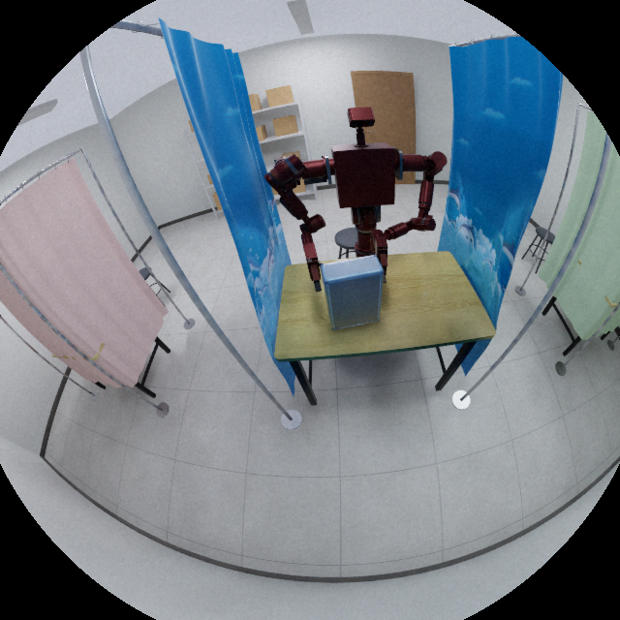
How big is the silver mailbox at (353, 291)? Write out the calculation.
Actual span ≈ 21.0 cm
Edges: (325, 297), (382, 287)
Span in the image = √((382 − 325)² + (297 − 287)²) = 58 px
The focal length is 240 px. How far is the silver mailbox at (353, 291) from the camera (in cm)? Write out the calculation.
Distance = focal length × actual span / span in the image = 240 × 21.0 / 58 = 86.9 cm
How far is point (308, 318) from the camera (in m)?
1.061
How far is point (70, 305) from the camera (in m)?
0.949
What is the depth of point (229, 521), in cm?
102.7
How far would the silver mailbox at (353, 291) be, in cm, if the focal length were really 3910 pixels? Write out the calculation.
Distance = focal length × actual span / span in the image = 3910 × 21.0 / 58 = 1415.7 cm
